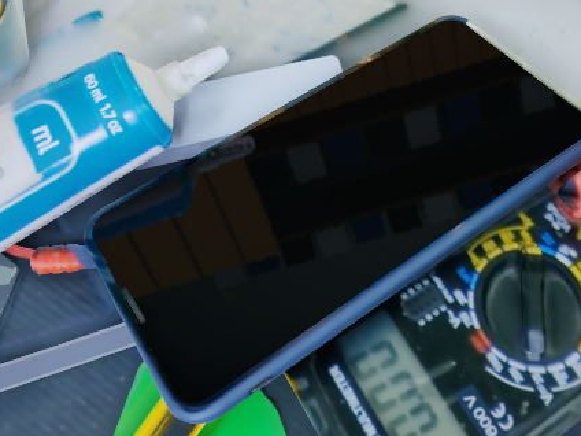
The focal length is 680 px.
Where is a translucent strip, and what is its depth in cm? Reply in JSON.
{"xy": [37, 366], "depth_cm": 20.9}
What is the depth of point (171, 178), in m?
0.226
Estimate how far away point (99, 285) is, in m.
0.230
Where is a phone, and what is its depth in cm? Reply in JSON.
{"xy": [306, 176], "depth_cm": 22.2}
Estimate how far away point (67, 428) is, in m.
0.211
